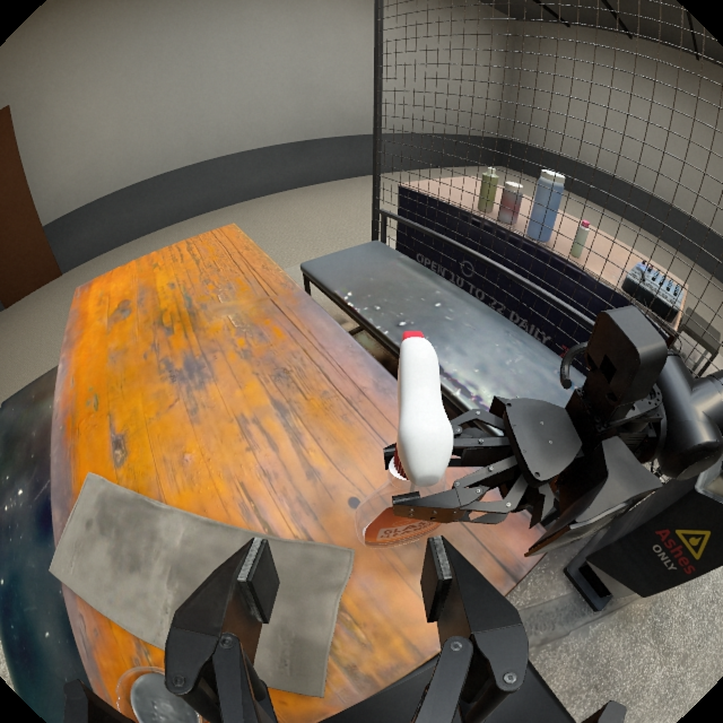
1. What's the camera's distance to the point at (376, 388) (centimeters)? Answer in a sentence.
The point at (376, 388) is at a depth of 50.9 cm.
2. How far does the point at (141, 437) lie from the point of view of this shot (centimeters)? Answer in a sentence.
Seen from the camera, the point at (141, 437) lies at a depth of 43.0 cm.
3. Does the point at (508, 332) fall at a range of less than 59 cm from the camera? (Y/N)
N.
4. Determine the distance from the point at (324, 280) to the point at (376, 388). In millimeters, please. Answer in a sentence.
The point at (324, 280) and the point at (376, 388) are 763 mm apart.
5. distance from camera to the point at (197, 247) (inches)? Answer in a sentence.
From the lens, the point at (197, 247) is about 35.5 in away.
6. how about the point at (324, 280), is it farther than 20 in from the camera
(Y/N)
Y.
